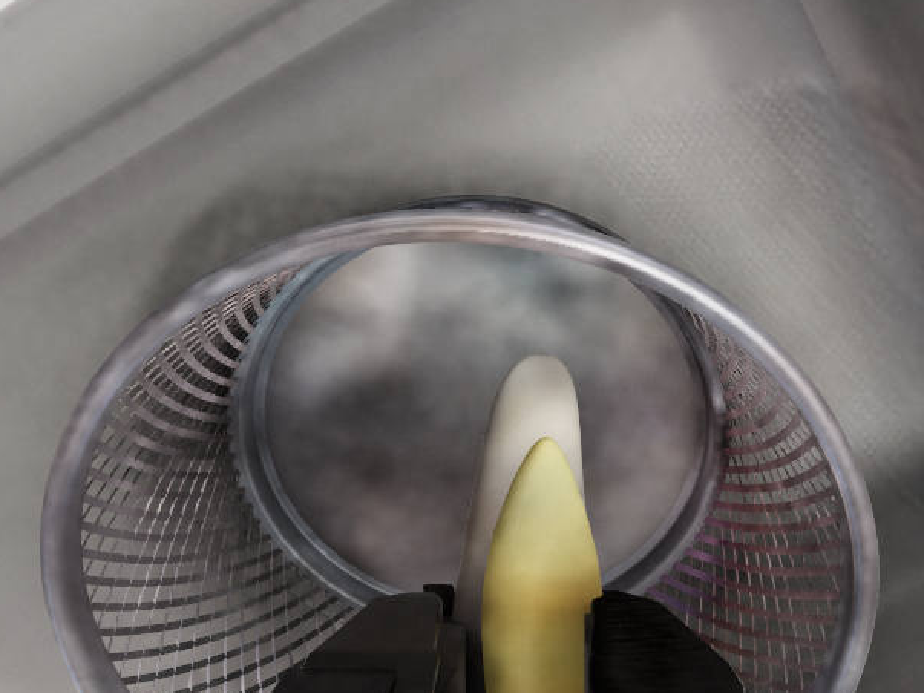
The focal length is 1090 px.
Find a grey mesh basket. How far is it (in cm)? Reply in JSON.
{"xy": [416, 307], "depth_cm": 17.8}
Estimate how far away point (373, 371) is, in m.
0.183
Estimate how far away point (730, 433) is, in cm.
17.9
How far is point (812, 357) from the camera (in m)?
0.183
